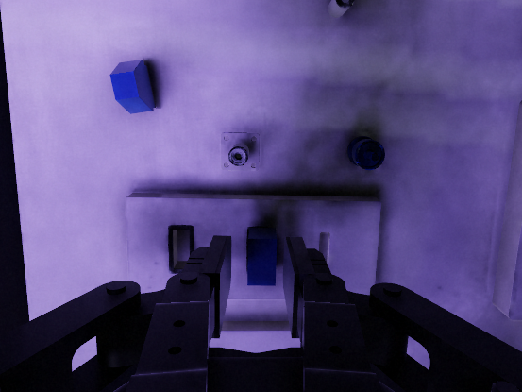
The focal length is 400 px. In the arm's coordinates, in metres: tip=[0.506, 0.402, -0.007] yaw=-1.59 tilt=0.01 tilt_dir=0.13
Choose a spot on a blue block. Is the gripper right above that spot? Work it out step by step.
Blue block: at (258, 239)
Going straight down, the gripper lands at: (257, 252)
Offset right in the image ≈ 0.000 m
Offset up in the image ≈ 0.005 m
Image right, in the arm's axes = (cos(yaw), sin(yaw)) = (cos(-1.59), sin(-1.59)) = (-0.019, -1.000)
Image up, in the arm's axes = (-sin(yaw), cos(yaw)) = (1.000, -0.019)
Move = offset right · image right + offset up · image up = 0.000 · (-0.019, -1.000) + 0.005 · (1.000, -0.019) = (0.005, 0.000) m
Target = tip + move = (0.506, 0.402) + (0.005, 0.000) = (0.511, 0.402) m
Length of the move = √(0.005² + 0.000²) = 0.005 m
Lined up (within 0.02 m)? 0.005 < 0.02, so yes
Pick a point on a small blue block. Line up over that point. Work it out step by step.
Small blue block: at (133, 74)
Going straight down, the gripper lands at: (257, 252)
Offset right in the image ≈ -0.048 m
Offset up in the image ≈ 0.070 m
Image right, in the arm's axes = (cos(yaw), sin(yaw)) = (cos(-1.59), sin(-1.59)) = (-0.019, -1.000)
Image up, in the arm's axes = (-sin(yaw), cos(yaw)) = (1.000, -0.019)
Move = offset right · image right + offset up · image up = -0.048 · (-0.019, -1.000) + 0.070 · (1.000, -0.019) = (0.071, 0.047) m
Target = tip + move = (0.506, 0.402) + (0.071, 0.047) = (0.577, 0.449) m
Length of the move = √(0.071² + 0.047²) = 0.085 m
Lined up to begin with (within 0.02 m)? 0.085 ≥ 0.02, so no
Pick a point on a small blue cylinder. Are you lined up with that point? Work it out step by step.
Small blue cylinder: at (361, 148)
Going straight down, the gripper lands at: (257, 252)
Offset right in the image ≈ 0.043 m
Offset up in the image ≈ 0.044 m
Image right, in the arm's axes = (cos(yaw), sin(yaw)) = (cos(-1.59), sin(-1.59)) = (-0.019, -1.000)
Image up, in the arm's axes = (-sin(yaw), cos(yaw)) = (1.000, -0.019)
Move = offset right · image right + offset up · image up = 0.043 · (-0.019, -1.000) + 0.044 · (1.000, -0.019) = (0.043, -0.044) m
Target = tip + move = (0.506, 0.402) + (0.043, -0.044) = (0.549, 0.358) m
Length of the move = √(0.043² + (-0.044)²) = 0.062 m
Lined up (within 0.02 m)? 0.062 ≥ 0.02, so no
